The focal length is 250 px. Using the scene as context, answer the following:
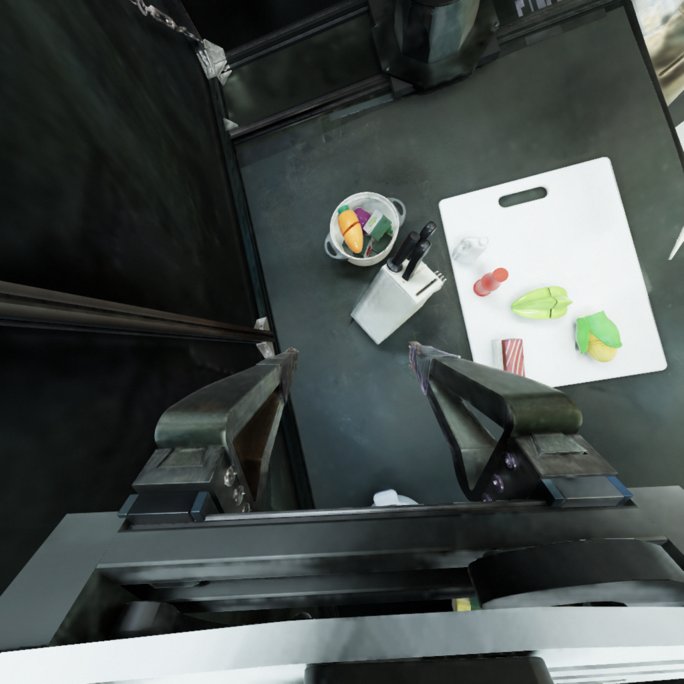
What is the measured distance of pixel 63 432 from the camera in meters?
0.17

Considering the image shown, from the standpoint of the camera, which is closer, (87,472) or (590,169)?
(87,472)

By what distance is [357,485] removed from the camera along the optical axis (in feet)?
1.51

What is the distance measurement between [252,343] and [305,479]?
266 mm

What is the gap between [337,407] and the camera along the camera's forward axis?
0.47 meters

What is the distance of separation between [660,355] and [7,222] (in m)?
0.76

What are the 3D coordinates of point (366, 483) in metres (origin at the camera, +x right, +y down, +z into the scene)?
(0.045, 0.260, 0.459)

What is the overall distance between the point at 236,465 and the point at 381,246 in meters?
0.42

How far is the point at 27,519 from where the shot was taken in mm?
141

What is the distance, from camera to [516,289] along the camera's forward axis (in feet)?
1.40

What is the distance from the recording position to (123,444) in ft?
0.65

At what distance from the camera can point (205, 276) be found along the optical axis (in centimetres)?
35.7

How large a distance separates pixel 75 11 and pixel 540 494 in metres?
0.53

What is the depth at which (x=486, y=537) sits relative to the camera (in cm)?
5.4

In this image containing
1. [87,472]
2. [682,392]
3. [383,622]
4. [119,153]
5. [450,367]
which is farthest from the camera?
[682,392]

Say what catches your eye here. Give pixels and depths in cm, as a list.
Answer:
- corn (597, 322): 37.4 cm
- toy star fruit (532, 307): 39.3 cm
- white knife block (379, 310): 38.7 cm

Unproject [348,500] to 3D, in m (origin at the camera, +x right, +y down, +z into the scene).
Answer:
(0.012, 0.293, 0.463)

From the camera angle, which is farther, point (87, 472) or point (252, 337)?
point (252, 337)
